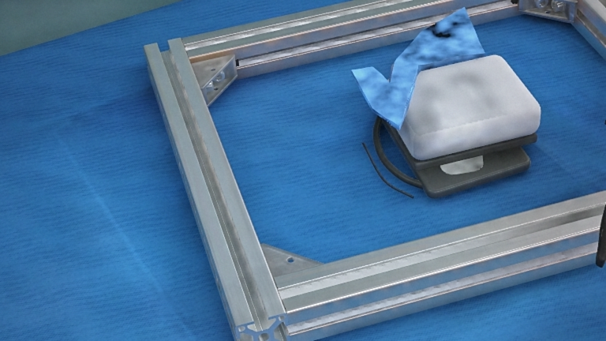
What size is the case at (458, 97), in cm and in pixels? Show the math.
Physical size ≈ 9.2 cm
Edge pixels: (394, 134), (511, 68)
Size in the image = √((511 - 394)² + (134 - 68)²) = 134 px
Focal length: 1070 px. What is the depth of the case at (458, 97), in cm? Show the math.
Distance = focal length × physical size / size in the image = 1070 × 9.2 / 134 = 73.5 cm
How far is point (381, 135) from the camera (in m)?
0.755
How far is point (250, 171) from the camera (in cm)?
73.5
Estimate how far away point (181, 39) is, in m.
0.816
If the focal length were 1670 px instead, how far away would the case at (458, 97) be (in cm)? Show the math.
Distance = focal length × physical size / size in the image = 1670 × 9.2 / 134 = 114.7 cm
